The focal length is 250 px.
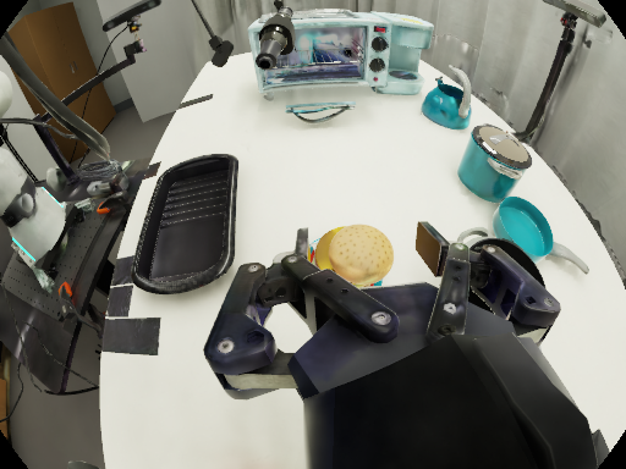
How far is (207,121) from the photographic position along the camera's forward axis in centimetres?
54.3

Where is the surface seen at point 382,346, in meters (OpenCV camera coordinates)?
(0.021, 0.035, 0.072)

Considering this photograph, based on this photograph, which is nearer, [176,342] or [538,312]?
[538,312]

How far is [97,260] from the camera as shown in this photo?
1.228 ft

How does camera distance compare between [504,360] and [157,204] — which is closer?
[504,360]

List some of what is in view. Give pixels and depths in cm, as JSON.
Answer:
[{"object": "teal kettle", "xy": [438, 103], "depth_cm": 46.0}, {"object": "teal pot", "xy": [495, 177], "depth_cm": 30.9}, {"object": "pot lid", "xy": [488, 142], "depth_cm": 30.2}, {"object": "teal frying pan", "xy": [534, 241], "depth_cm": 29.9}, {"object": "toy food", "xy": [373, 263], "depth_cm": 22.7}, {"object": "black baking pan", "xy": [188, 247], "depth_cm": 32.5}]

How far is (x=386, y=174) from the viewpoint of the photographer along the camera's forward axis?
0.393m

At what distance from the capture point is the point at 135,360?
0.769 feet

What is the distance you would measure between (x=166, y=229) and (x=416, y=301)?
37.0cm

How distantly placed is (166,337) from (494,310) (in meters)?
0.321

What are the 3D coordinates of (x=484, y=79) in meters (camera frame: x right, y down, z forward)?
(0.671, -0.604, 0.703)

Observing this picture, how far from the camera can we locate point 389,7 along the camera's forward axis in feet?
3.275

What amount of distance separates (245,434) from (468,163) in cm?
47.3

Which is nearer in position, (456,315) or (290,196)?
(456,315)

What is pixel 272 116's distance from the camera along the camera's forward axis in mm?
523

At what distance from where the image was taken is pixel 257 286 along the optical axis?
0.350 ft

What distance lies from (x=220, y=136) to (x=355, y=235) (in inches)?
15.92

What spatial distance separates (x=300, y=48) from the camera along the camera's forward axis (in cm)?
58.8
